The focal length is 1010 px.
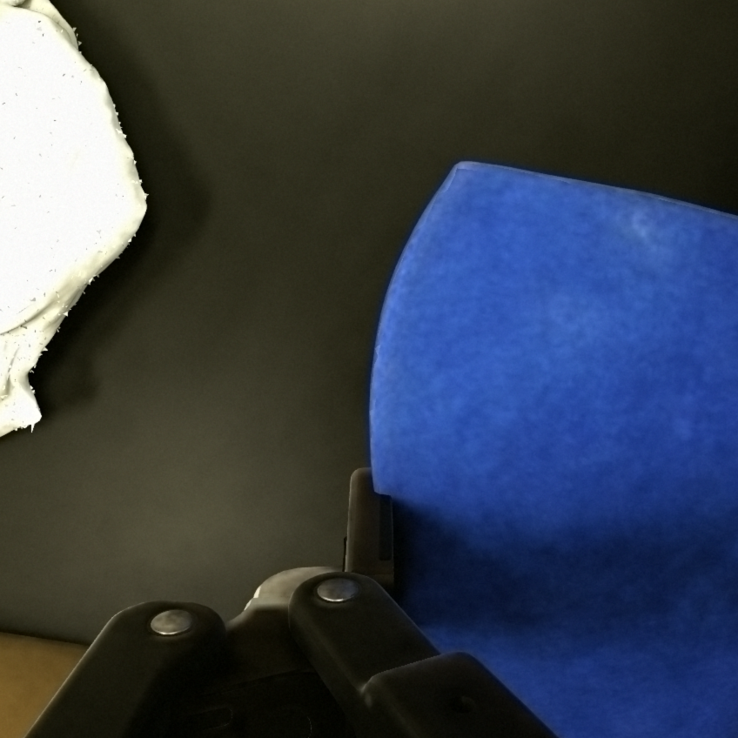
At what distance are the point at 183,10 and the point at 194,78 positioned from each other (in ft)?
0.054

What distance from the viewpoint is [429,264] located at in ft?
0.472

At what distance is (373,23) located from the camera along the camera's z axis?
25.0 centimetres

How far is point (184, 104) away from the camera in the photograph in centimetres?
25.6

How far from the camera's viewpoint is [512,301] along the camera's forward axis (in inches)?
5.61

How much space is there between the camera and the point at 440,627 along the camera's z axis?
0.509ft

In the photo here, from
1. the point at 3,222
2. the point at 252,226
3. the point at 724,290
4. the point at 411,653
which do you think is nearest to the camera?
the point at 411,653

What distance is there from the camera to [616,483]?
14.6 cm

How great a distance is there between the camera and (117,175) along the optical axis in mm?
242

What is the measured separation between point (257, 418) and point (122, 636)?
0.559 ft

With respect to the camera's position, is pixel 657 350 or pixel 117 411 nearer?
pixel 657 350

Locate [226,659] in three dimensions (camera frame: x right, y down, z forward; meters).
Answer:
(-0.016, 0.033, 0.117)

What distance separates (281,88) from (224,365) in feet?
0.249

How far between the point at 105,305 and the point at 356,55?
9.4 cm

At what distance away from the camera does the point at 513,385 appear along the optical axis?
144 millimetres

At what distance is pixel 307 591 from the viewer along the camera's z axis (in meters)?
0.121

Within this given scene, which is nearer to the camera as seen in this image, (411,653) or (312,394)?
(411,653)

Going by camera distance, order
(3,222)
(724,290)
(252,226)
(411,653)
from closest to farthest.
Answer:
1. (411,653)
2. (724,290)
3. (3,222)
4. (252,226)

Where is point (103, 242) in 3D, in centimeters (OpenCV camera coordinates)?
(-6.4, -3.0, 24.1)

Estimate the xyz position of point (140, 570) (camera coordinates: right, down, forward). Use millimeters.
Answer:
(-67, 59, 297)

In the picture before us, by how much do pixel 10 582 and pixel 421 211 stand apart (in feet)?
0.531

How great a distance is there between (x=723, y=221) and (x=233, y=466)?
178 millimetres

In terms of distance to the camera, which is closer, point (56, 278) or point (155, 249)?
point (56, 278)
